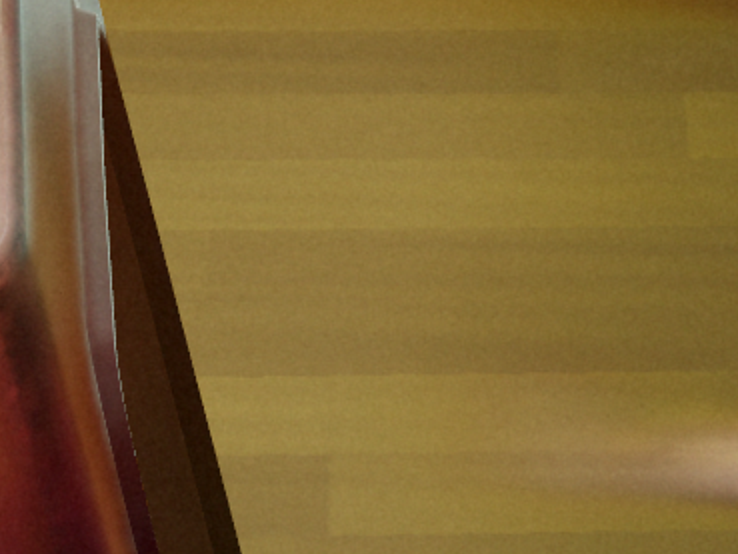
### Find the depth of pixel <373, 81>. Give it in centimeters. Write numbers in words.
two hundred twenty-nine centimetres

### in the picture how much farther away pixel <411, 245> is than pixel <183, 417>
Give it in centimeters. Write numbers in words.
forty-six centimetres

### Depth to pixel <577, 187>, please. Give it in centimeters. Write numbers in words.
two hundred twenty-two centimetres

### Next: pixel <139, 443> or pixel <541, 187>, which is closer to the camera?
pixel <139, 443>

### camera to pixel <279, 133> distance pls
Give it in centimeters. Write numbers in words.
two hundred twenty-five centimetres

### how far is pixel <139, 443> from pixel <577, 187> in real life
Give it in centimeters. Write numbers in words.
forty-two centimetres

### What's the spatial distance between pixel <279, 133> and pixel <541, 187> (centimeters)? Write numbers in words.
thirteen centimetres

